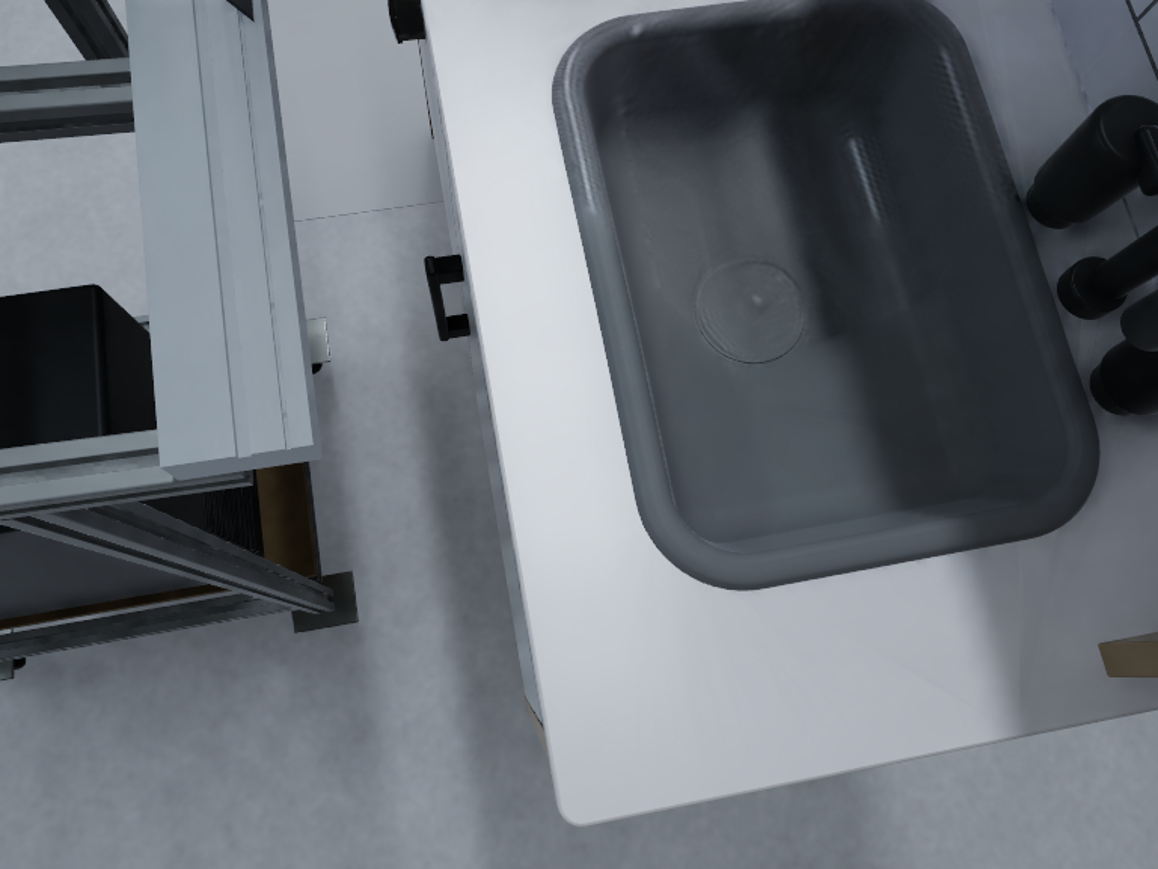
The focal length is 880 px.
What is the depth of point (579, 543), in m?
0.318
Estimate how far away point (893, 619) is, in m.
0.316
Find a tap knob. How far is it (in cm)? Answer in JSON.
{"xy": [1104, 150], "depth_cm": 31.2}
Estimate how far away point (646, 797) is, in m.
0.297
